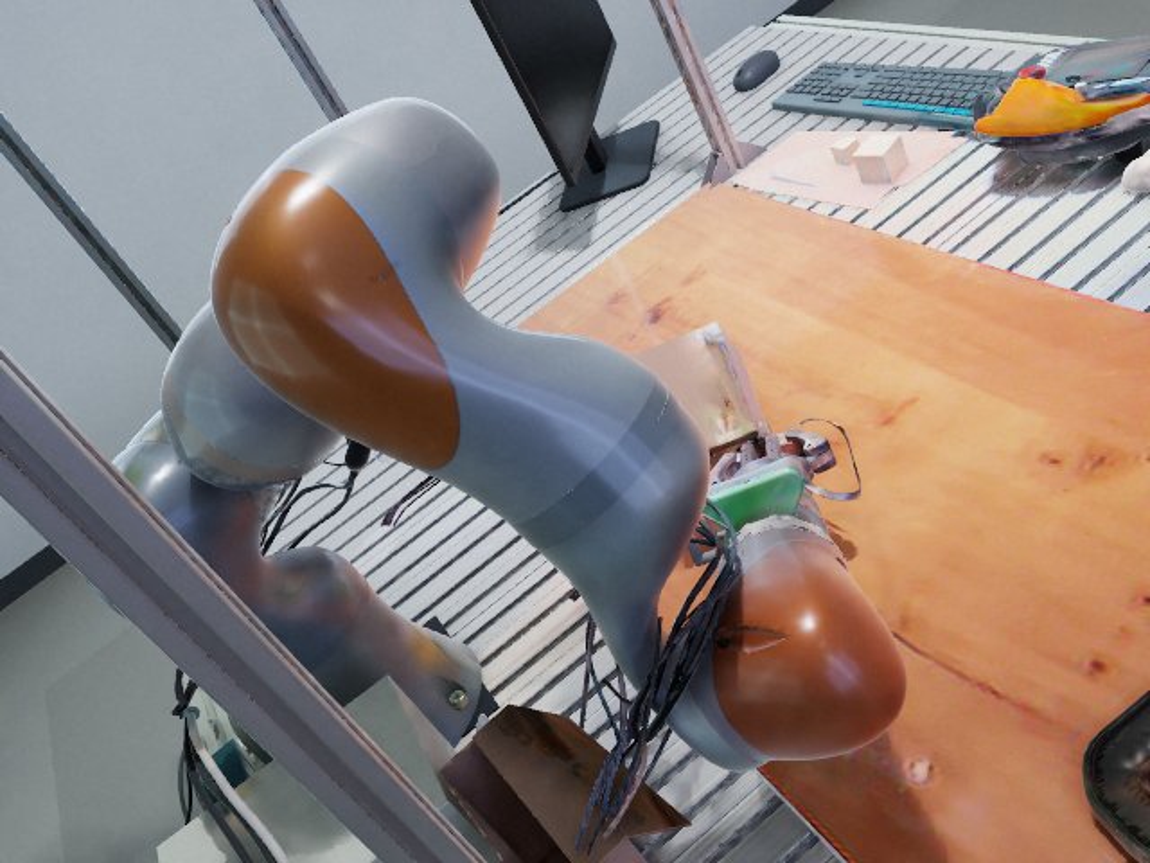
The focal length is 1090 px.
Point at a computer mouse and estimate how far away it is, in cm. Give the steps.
Position in the image: (751, 78)
Edge pixels: (735, 91), (774, 52)
Apparent size = √((774 − 735)² + (91 − 52)²) = 55 px
Actual size ≈ 9.5 cm
Depth = focal length × actual size / apparent size = 1090 × 9.5 / 55 = 188.3 cm
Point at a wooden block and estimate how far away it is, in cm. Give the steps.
Position in the image: (868, 160)
Edge pixels: (853, 160), (907, 160)
Apparent size = 907 − 853 = 54 px
Actual size ≈ 7.3 cm
Depth = focal length × actual size / apparent size = 1090 × 7.3 / 54 = 147.4 cm
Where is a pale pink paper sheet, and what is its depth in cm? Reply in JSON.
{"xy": [838, 184], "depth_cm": 154.6}
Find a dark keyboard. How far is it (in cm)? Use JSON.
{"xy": [913, 94], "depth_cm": 160.7}
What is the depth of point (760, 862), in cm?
85.0
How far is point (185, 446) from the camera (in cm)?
78.2
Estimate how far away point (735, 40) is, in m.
2.123
